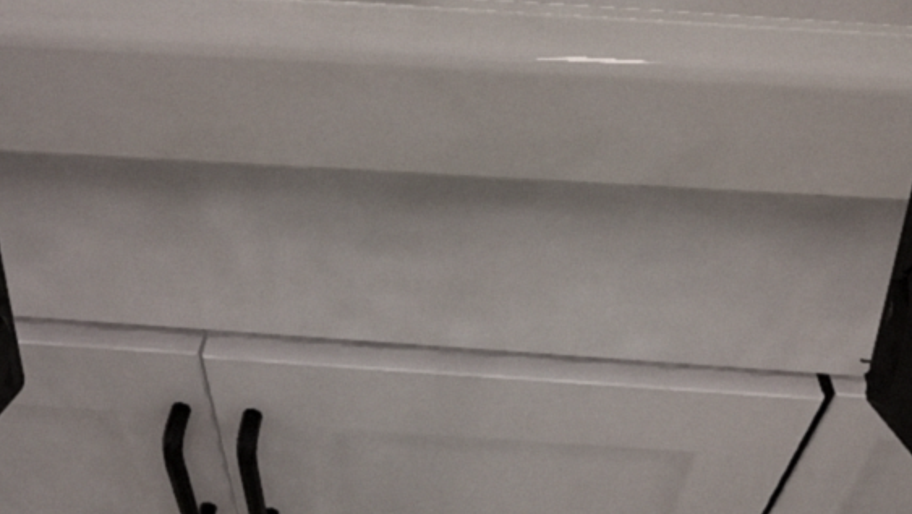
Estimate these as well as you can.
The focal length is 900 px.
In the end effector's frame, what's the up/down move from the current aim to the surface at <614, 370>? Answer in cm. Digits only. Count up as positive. -17
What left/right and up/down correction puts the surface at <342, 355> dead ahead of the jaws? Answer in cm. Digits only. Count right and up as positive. -5, -16
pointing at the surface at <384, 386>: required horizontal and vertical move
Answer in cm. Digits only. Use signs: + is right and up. -3, -17
